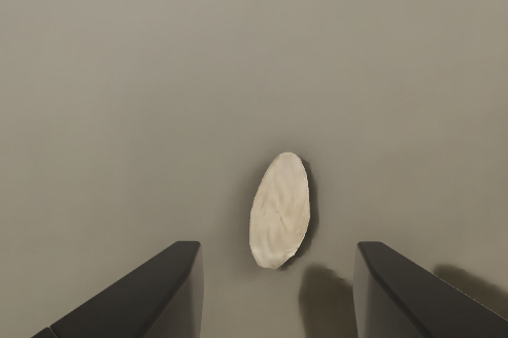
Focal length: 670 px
the surface at x=461, y=194 offset from the gripper tips along pointing direction (centimeters) = 3.6
lateral move to align with the surface at x=461, y=194 (centimeters) = right by 4.0
